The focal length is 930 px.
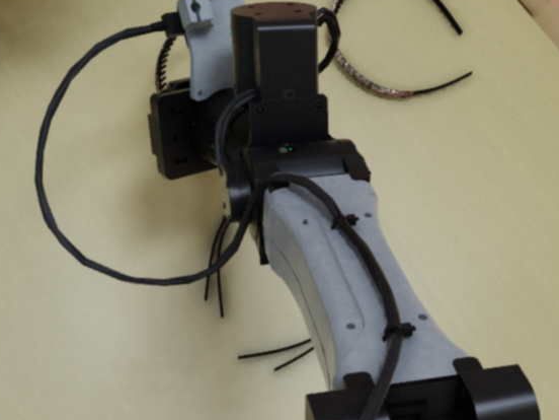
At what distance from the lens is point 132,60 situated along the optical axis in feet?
2.857

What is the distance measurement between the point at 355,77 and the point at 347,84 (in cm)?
1.4

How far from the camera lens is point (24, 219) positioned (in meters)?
0.816

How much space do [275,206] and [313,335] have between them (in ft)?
0.268

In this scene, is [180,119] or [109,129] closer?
[180,119]

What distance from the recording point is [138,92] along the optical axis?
2.830ft

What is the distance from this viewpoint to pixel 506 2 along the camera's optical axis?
0.940m

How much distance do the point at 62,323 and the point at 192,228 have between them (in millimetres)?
139

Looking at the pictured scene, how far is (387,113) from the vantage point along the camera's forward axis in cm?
88.9

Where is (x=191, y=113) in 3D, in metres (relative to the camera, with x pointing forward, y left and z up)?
(0.688, 0.065, 0.071)

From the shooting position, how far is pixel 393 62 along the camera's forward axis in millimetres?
905

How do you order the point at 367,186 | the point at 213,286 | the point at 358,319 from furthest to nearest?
the point at 213,286 > the point at 367,186 > the point at 358,319

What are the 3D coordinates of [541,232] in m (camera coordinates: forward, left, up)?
(0.874, -0.247, -0.022)

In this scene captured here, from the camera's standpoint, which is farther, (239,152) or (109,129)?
(109,129)

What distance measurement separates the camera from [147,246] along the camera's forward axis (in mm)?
823

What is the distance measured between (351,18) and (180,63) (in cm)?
17.5

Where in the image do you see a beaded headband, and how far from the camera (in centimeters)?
(158, 68), 78.6 centimeters

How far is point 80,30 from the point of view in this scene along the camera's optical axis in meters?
0.872
